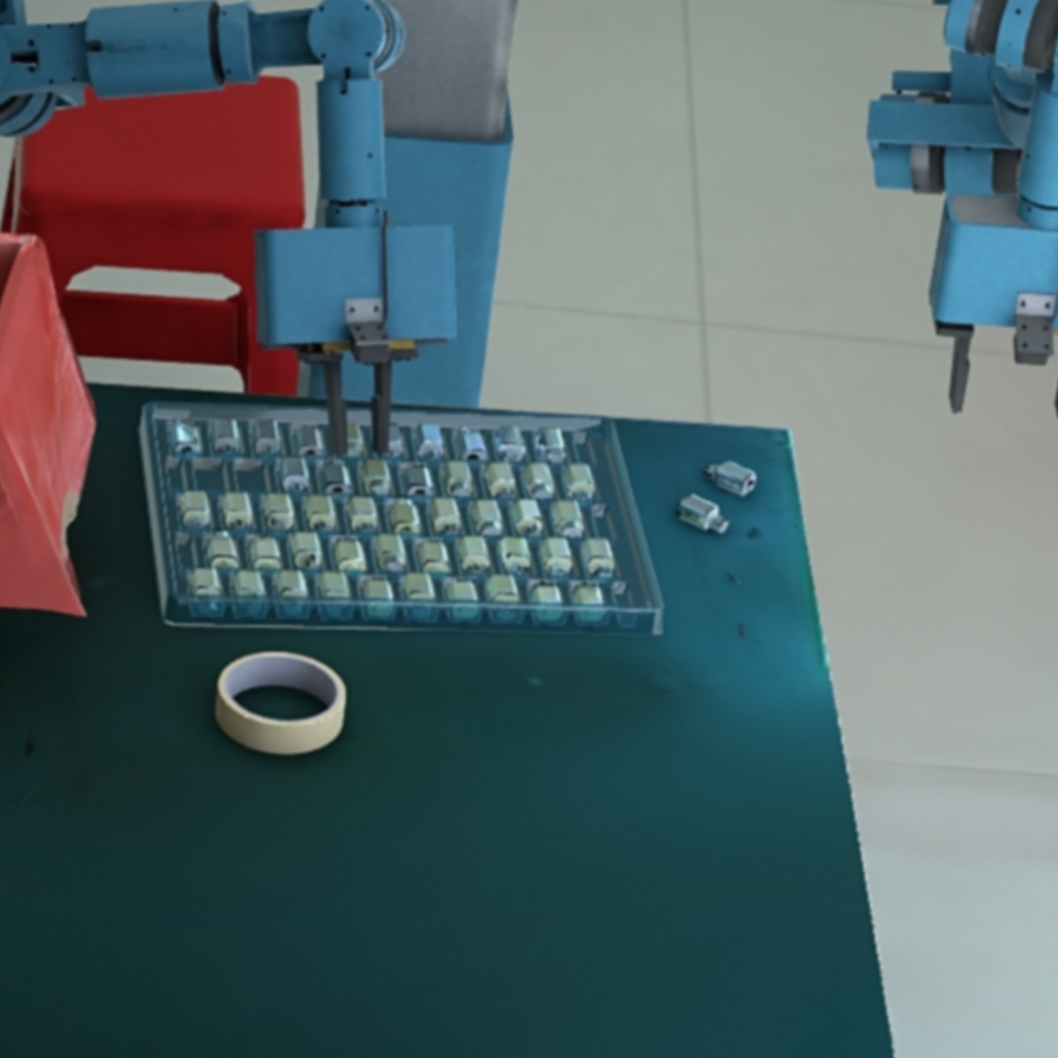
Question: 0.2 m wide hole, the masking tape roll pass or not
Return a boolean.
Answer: True

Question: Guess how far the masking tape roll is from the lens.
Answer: 3.5 m.

